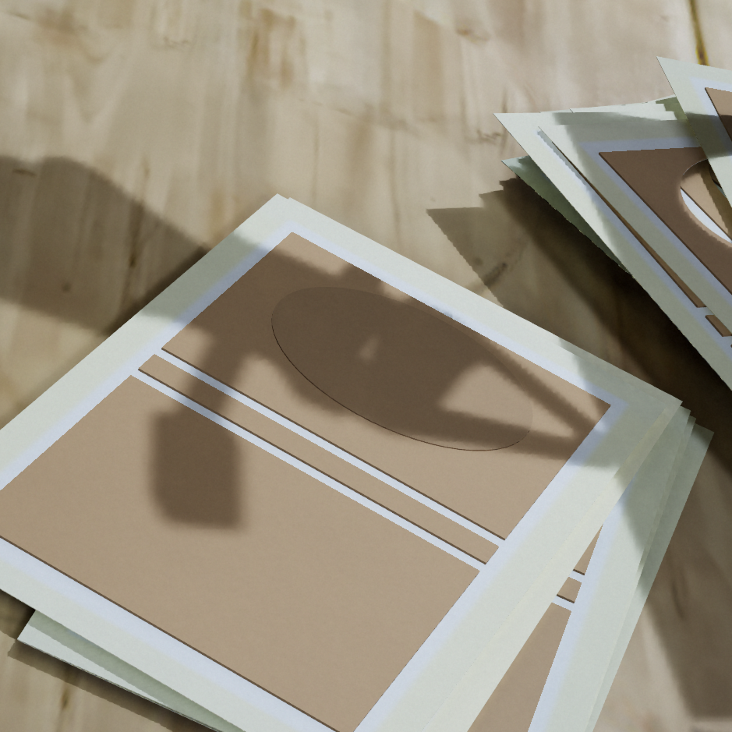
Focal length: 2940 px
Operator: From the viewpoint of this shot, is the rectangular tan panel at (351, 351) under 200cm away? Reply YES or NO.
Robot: YES
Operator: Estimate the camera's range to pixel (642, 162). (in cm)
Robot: 110.2cm
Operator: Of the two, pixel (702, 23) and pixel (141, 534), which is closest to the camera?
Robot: Pixel (141, 534)
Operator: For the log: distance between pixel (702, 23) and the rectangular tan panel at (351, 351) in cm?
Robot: 38.9cm
